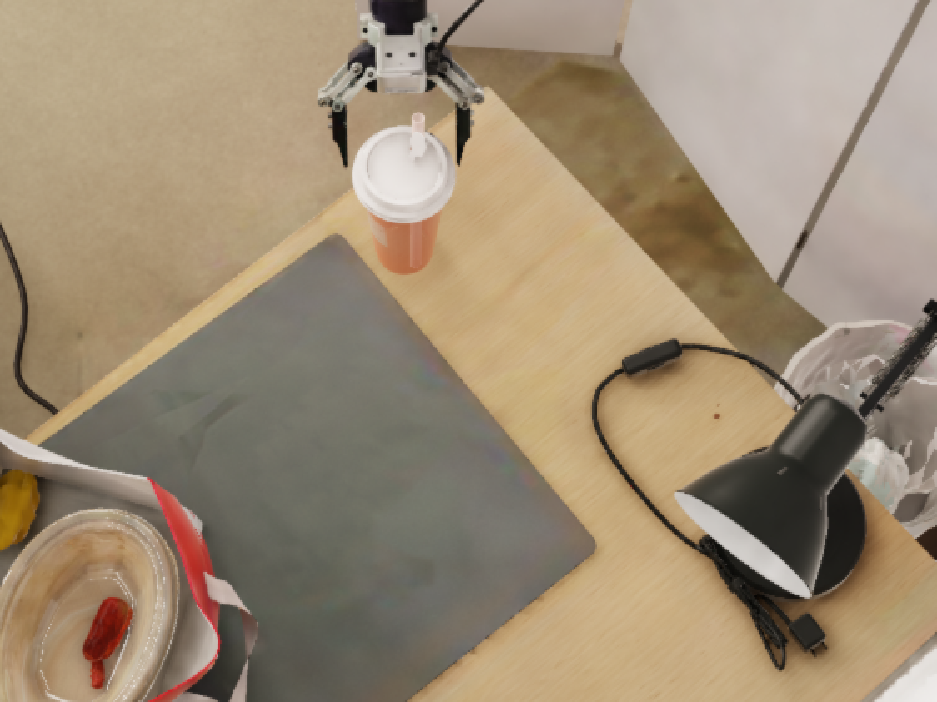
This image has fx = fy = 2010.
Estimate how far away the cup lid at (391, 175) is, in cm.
179.5
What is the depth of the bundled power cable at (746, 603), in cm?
178.2
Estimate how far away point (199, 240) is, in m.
2.753
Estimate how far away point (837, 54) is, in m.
2.198
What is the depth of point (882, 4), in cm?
204.6
